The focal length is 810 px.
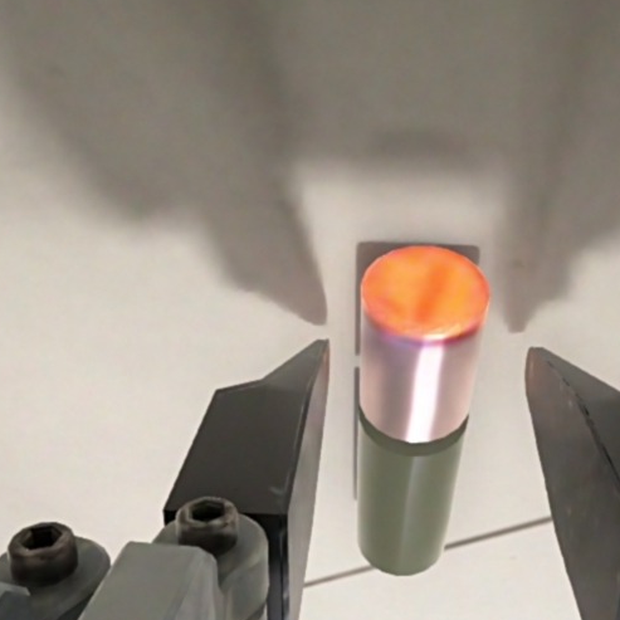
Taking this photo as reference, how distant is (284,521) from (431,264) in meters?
0.06

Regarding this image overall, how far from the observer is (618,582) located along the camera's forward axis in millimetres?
76

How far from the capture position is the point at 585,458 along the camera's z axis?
9.1 cm

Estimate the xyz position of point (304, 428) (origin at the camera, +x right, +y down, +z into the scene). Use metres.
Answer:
(0.000, 0.014, 0.091)

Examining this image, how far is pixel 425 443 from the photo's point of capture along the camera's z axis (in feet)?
0.45

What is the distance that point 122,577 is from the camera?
55 mm

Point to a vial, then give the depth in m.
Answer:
(425,399), 0.126 m

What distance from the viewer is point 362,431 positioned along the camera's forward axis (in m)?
0.14

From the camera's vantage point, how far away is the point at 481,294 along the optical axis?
4.71 inches

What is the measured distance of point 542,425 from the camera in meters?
0.12

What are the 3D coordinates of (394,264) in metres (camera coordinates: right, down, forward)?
(0.013, -0.007, 0.125)

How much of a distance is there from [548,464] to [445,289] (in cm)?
3.0

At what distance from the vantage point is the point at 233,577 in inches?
2.57
